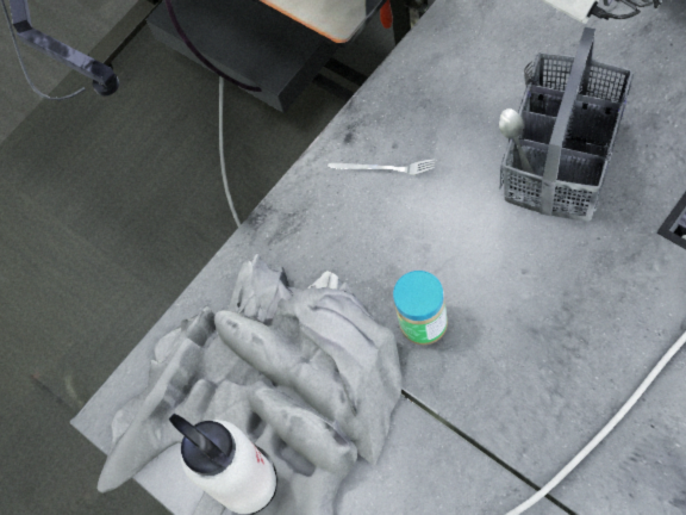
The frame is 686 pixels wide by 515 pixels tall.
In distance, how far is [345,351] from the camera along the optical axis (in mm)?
1419

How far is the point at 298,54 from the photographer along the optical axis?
2.601m

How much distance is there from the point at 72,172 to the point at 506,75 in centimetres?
161.9

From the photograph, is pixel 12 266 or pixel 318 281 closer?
pixel 318 281

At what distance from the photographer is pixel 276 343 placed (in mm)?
1448

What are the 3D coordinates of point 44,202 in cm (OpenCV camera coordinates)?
(-87.8, -16.3, 286.5)

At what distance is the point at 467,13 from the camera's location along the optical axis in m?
1.763

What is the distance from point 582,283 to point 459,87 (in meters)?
0.415

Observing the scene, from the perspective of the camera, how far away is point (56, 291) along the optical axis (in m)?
2.735

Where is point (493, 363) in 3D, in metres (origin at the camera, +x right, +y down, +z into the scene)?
(0.228, 0.160, 1.488)

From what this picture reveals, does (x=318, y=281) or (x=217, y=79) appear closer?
(x=318, y=281)

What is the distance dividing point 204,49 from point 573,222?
1408 mm

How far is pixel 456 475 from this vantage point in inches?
56.31

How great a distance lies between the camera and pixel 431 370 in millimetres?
1496

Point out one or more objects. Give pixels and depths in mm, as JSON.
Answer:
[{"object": "grey rack", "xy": [592, 121], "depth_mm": 1571}, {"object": "spoon", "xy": [515, 121], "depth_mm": 1478}, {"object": "white water bottle", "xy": [253, 467], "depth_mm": 1313}, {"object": "grey cloth", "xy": [338, 405], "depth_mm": 1414}]

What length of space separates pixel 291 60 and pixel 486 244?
3.938 feet

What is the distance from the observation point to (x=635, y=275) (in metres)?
1.516

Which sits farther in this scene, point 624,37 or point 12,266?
point 12,266
